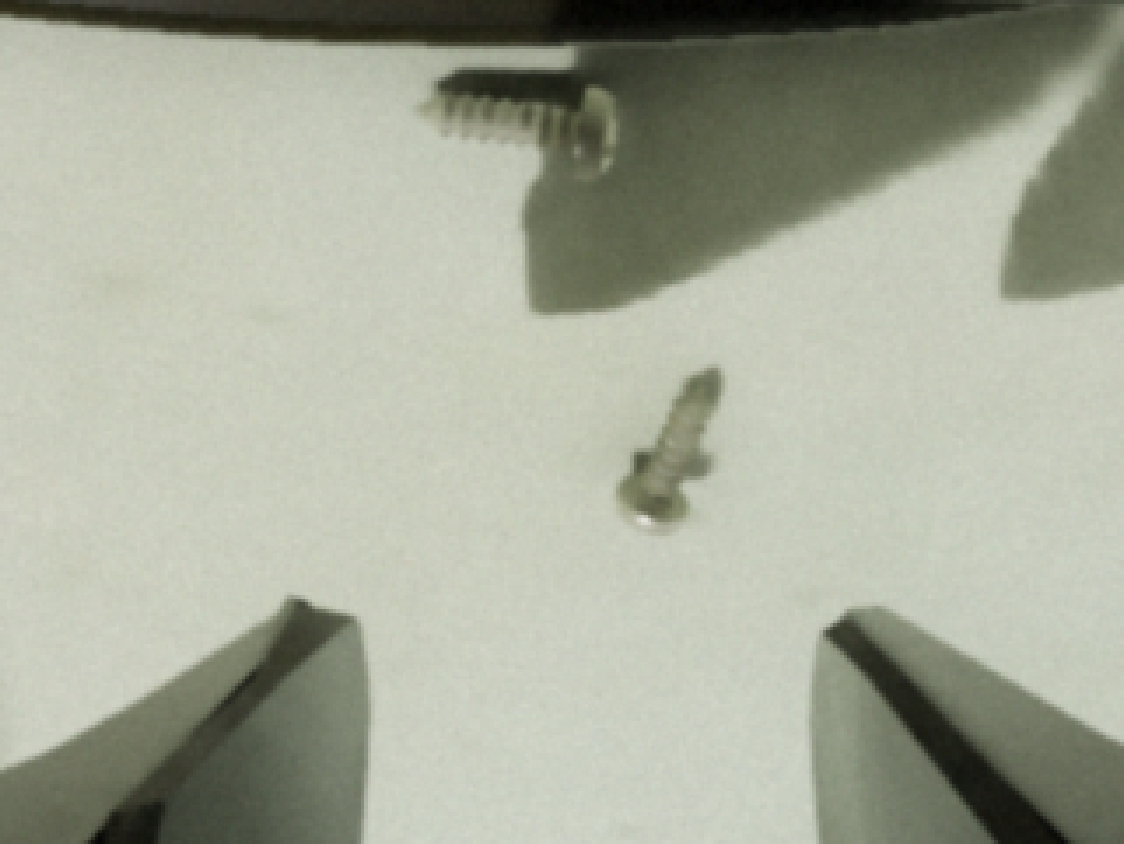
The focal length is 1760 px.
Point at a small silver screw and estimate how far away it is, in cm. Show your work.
Location: (663, 478)
Edge pixels: (645, 532), (674, 399)
Span in the image = √((674 - 645)² + (532 - 399)²) = 136 px
Physical span ≈ 1.2 cm
Depth = focal length · physical span / span in the image = 1760 · 1.2 / 136 = 15.5 cm
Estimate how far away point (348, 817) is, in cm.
11.6
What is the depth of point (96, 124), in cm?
13.0
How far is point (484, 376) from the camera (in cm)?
14.8
